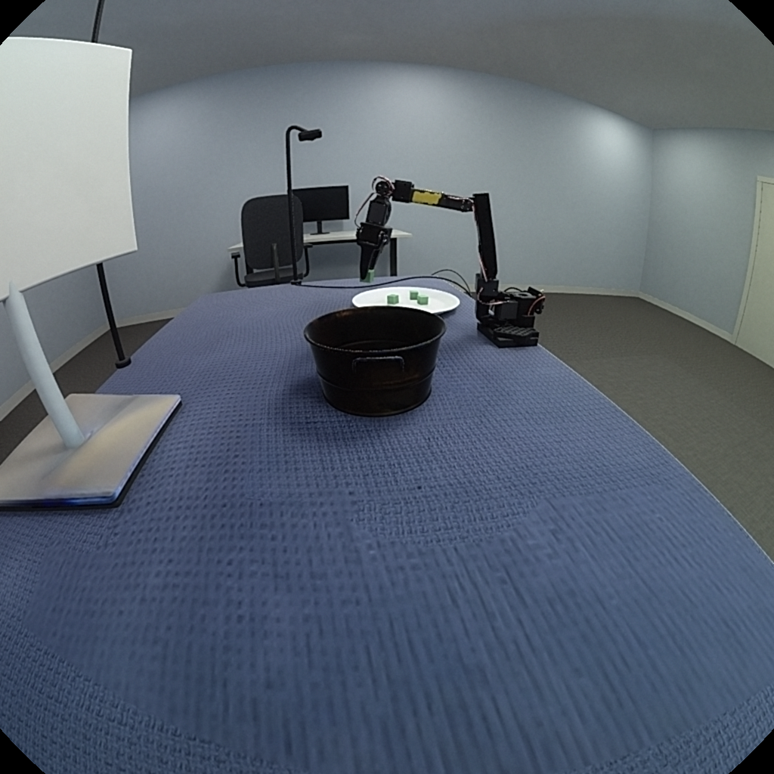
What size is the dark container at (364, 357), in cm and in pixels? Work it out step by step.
True span ≈ 14.0 cm
Edge pixels: (314, 361), (436, 361)
Apparent span = 436 - 314 = 122 px
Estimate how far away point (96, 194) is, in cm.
29.5
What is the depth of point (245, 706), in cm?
13.5
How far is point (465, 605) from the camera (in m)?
0.202
